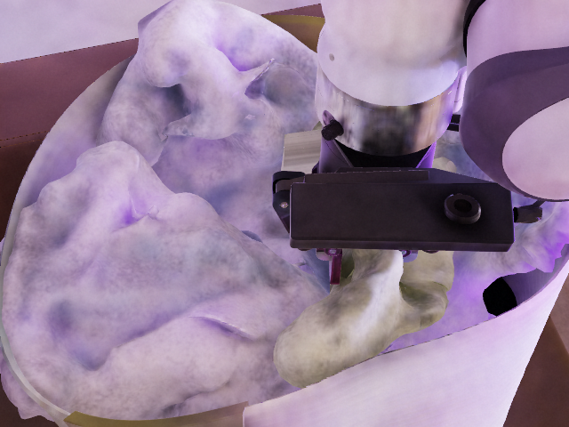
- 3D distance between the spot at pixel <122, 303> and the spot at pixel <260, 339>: 10.3 centimetres.
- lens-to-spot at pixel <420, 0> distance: 75.2 centimetres.
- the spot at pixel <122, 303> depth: 100.1 centimetres.
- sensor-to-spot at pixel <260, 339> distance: 99.2 centimetres.
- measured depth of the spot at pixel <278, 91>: 113.8 centimetres.
